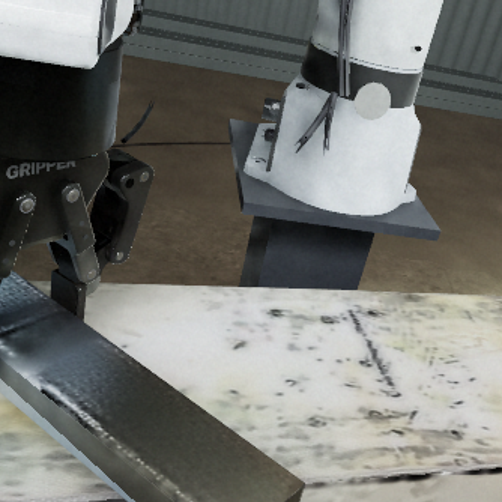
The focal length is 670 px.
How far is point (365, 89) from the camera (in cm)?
60.4
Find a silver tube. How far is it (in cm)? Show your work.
Location: (191, 468)
Edge pixels: (93, 473), (162, 379)
Apparent span = √((162 − 93)² + (473 − 379)²) = 117 px
Physical span ≈ 5.5 cm
Depth = focal length × physical span / apparent span = 670 × 5.5 / 117 = 31.5 cm
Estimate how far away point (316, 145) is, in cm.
63.5
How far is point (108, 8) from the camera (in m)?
0.240
